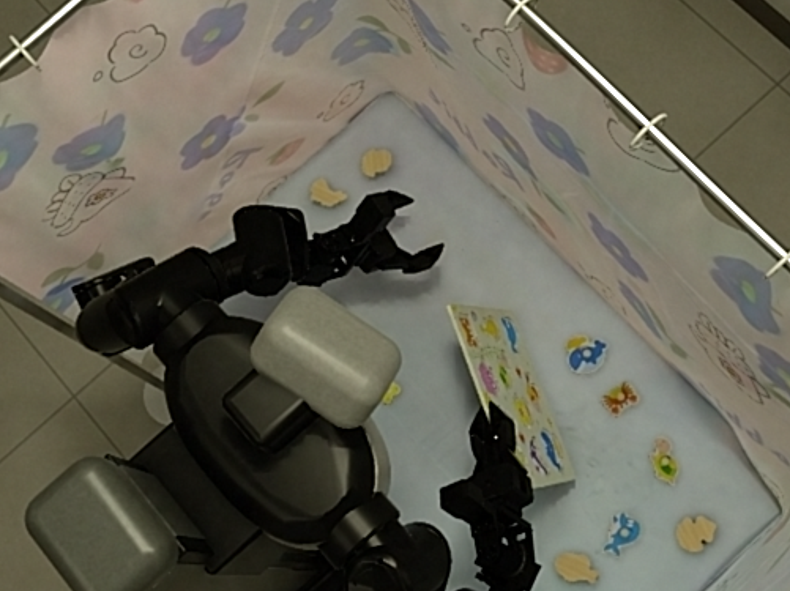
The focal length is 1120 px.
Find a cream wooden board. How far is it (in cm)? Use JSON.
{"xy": [538, 432], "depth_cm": 179.0}
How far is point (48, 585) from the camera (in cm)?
270.4
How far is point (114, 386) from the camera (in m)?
2.797
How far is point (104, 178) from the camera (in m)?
1.539
